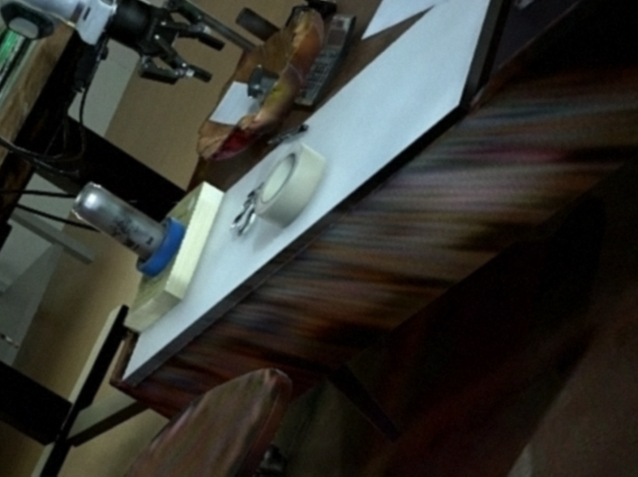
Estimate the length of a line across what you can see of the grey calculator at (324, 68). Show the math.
Actual size ≈ 14.3 cm
Opposite edges: (307, 105), (350, 15)
Apparent size = √((350 − 307)² + (105 − 15)²) = 100 px
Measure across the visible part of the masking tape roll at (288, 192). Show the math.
Actual size ≈ 11.2 cm
Opposite edges: (266, 221), (313, 151)
Apparent size = √((313 − 266)² + (221 − 151)²) = 84 px
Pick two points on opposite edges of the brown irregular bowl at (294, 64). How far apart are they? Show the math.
Actual size ≈ 27.0 cm
Opposite edges: (214, 160), (314, 10)
Apparent size = √((314 − 214)² + (160 − 10)²) = 180 px
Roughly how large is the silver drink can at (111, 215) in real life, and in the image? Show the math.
Actual size ≈ 14.3 cm
Opposite edges: (78, 194), (159, 246)
Apparent size = √((159 − 78)² + (246 − 194)²) = 96 px
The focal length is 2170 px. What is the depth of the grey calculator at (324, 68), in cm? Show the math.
Depth = focal length × actual size ÷ apparent size = 2170 × 14.3 ÷ 100 = 310.3 cm
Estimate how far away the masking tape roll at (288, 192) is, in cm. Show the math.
Depth = focal length × actual size ÷ apparent size = 2170 × 11.2 ÷ 84 = 289.3 cm
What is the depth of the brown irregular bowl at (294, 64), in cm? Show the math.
Depth = focal length × actual size ÷ apparent size = 2170 × 27.0 ÷ 180 = 325.5 cm
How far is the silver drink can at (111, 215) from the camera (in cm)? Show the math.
Depth = focal length × actual size ÷ apparent size = 2170 × 14.3 ÷ 96 = 323.2 cm
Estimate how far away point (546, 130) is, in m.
2.547
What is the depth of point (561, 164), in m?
2.584
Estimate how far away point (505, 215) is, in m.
2.681
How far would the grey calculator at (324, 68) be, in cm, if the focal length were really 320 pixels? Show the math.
Depth = focal length × actual size ÷ apparent size = 320 × 14.3 ÷ 100 = 45.8 cm
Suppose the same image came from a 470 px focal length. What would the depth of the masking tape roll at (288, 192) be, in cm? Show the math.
Depth = focal length × actual size ÷ apparent size = 470 × 11.2 ÷ 84 = 62.7 cm
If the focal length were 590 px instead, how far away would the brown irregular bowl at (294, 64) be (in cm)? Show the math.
Depth = focal length × actual size ÷ apparent size = 590 × 27.0 ÷ 180 = 88.5 cm
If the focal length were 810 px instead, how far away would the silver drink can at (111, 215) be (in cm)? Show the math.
Depth = focal length × actual size ÷ apparent size = 810 × 14.3 ÷ 96 = 120.7 cm
